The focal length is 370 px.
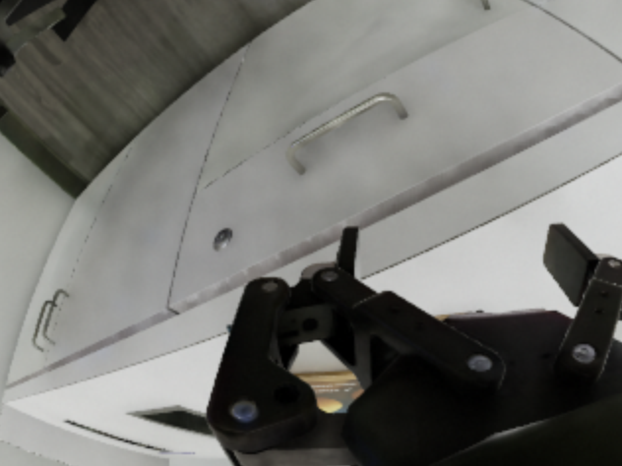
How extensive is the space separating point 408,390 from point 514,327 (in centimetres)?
3.5

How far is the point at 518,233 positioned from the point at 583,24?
0.203 m

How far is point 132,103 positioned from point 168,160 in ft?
1.947

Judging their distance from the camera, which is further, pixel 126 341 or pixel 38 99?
pixel 38 99

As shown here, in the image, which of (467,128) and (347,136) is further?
(347,136)

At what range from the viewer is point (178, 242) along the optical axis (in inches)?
15.93

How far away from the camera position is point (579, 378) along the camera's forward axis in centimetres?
6.0

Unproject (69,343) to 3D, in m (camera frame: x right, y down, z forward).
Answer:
(-0.391, 0.180, 0.490)

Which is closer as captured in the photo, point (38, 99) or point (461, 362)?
point (461, 362)

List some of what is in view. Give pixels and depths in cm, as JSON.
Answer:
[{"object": "cabinet door", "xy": [341, 65], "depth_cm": 41.2}]

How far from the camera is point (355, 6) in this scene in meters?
0.532

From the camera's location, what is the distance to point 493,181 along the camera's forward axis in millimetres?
197

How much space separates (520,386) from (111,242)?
25.64 inches

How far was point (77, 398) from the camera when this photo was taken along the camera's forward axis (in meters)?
0.477

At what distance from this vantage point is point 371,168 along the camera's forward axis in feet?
0.886

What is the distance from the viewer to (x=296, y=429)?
0.070 meters

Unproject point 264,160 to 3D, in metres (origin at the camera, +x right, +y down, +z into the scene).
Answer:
(-0.050, -0.075, 0.382)

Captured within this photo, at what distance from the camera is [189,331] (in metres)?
0.303
